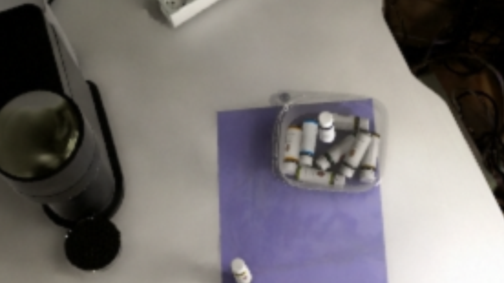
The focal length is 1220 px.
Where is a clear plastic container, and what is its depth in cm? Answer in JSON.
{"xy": [366, 167], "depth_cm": 189.6}
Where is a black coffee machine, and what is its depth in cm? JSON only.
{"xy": [68, 139], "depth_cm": 168.1}
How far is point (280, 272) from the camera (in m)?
1.901
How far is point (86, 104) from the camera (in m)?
1.923
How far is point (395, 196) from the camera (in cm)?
193.5
